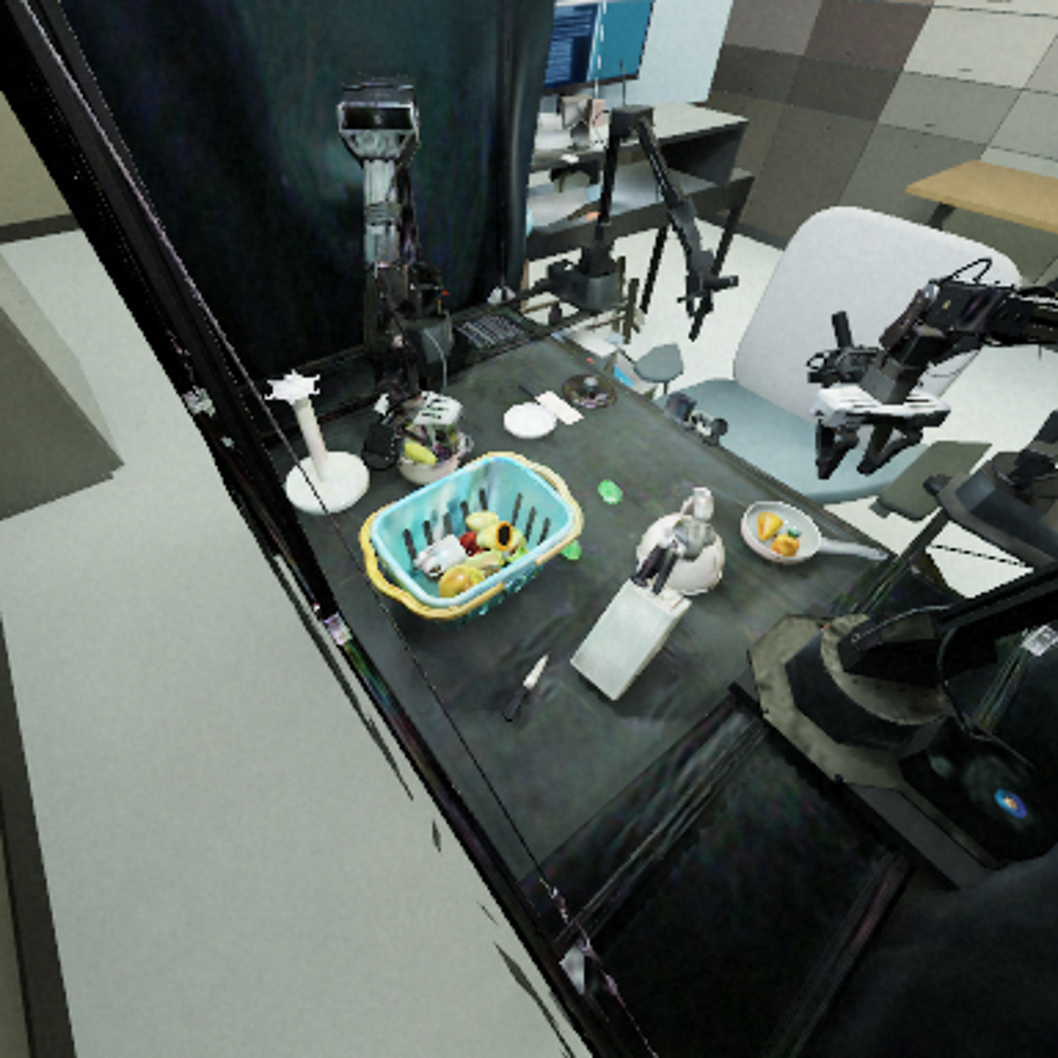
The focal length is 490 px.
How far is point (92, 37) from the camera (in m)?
0.604
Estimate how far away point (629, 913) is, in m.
0.478
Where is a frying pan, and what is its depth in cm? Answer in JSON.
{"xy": [792, 513], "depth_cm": 79.3}
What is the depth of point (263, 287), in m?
0.907
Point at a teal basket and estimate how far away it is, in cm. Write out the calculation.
Position in the image: (420, 508)
Endpoints: (436, 482), (508, 597)
Apparent size = sqrt((508 - 436)^2 + (597 - 482)^2) = 136 px
Real size ≈ 18.9 cm
Depth = focal length * real size / apparent size = 490 * 18.9 / 136 = 68.1 cm
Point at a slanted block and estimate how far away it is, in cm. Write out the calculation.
Position in the image: (613, 659)
Endpoints: (603, 616), (655, 653)
Apparent size = sqrt((655 - 603)^2 + (653 - 616)^2) = 64 px
Real size ≈ 7.1 cm
Depth = focal length * real size / apparent size = 490 * 7.1 / 64 = 54.4 cm
